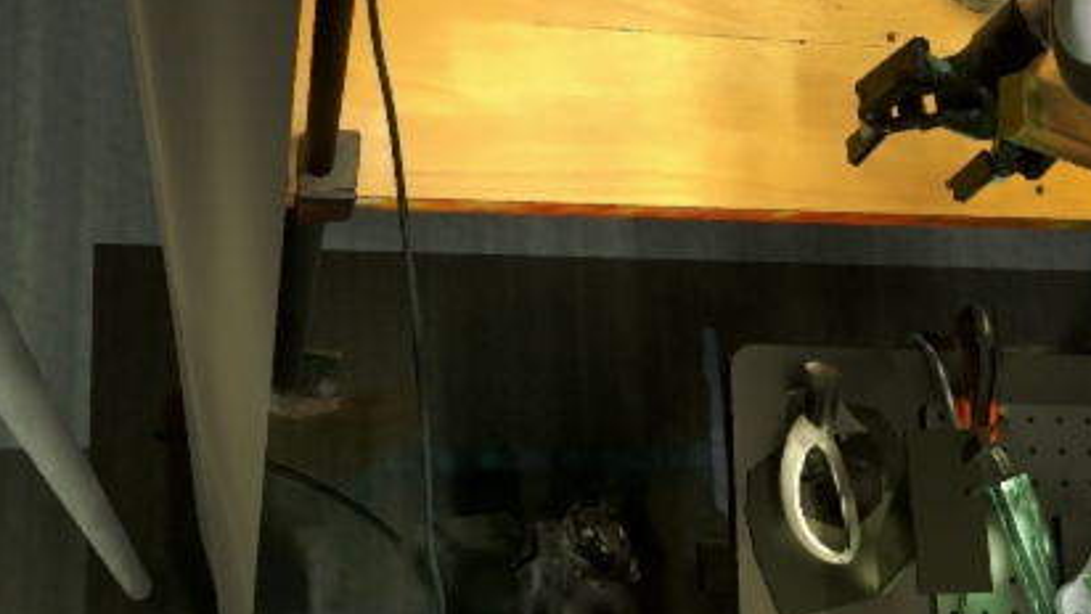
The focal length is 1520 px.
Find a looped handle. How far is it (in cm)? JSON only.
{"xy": [816, 430], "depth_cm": 112.4}
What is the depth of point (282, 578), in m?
1.861
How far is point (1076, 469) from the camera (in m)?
1.201
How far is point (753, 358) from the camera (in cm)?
116.5
